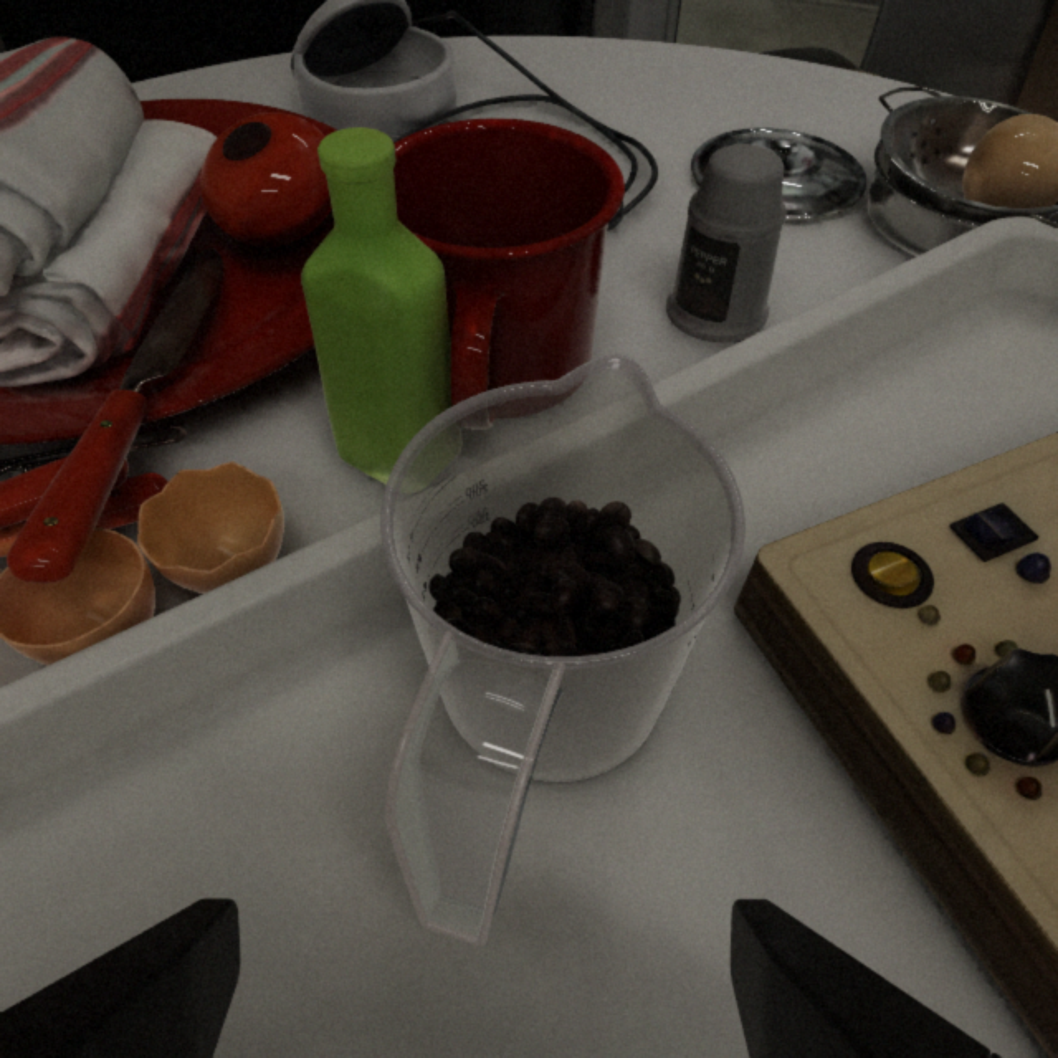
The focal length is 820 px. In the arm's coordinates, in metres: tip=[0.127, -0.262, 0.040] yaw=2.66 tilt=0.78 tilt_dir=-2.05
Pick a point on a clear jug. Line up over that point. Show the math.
Clear jug: pixel (604, 711)
Spot straight below the gripper: (505, 1049)
Error right in the image: about 0.022 m
Error up in the image: about 0.061 m
Image right, in the arm's axes = (cos(yaw), sin(yaw)) = (cos(2.66), sin(2.66)) = (-0.886, 0.463)
Image up, in the arm's axes = (-sin(yaw), cos(yaw)) = (-0.463, -0.886)
Move = error right * image right + error up * image up = 0.022 * (-0.886, 0.463) + 0.061 * (-0.463, -0.886) = (-0.048, -0.044) m
Target = tip + move = (0.127, -0.262) + (-0.048, -0.044) = (0.079, -0.306) m
Distance to move = sqrt((-0.048)^2 + (-0.044)^2) = 0.065 m
Lined up to begin with (within 0.02 m)? 0.065 >= 0.02, so no
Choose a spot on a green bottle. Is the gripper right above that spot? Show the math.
Green bottle: pixel (366, 394)
Spot straight below the gripper: (505, 1049)
Error right in the image: about -0.049 m
Error up in the image: about 0.181 m
Image right, in the arm's axes = (cos(yaw), sin(yaw)) = (cos(2.66), sin(2.66)) = (-0.886, 0.463)
Image up, in the arm's axes = (-sin(yaw), cos(yaw)) = (-0.463, -0.886)
Move = error right * image right + error up * image up = -0.049 * (-0.886, 0.463) + 0.181 * (-0.463, -0.886) = (-0.040, -0.183) m
Target = tip + move = (0.127, -0.262) + (-0.040, -0.183) = (0.087, -0.445) m
Distance to move = sqrt((-0.040)^2 + (-0.183)^2) = 0.187 m
Lined up (within 0.02 m)? 0.187 >= 0.02, so no
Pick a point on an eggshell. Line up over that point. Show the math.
Eggshell: pixel (189, 516)
Spot straight below the gripper: (505, 1049)
Error right in the image: about -0.111 m
Error up in the image: about 0.153 m
Image right, in the arm's axes = (cos(yaw), sin(yaw)) = (cos(2.66), sin(2.66)) = (-0.886, 0.463)
Image up, in the arm's axes = (-sin(yaw), cos(yaw)) = (-0.463, -0.886)
Move = error right * image right + error up * image up = -0.111 * (-0.886, 0.463) + 0.153 * (-0.463, -0.886) = (0.028, -0.187) m
Target = tip + move = (0.127, -0.262) + (0.028, -0.187) = (0.155, -0.449) m
Distance to move = sqrt(0.028^2 + (-0.187)^2) = 0.189 m
Lined up to begin with (within 0.02 m)? 0.189 >= 0.02, so no
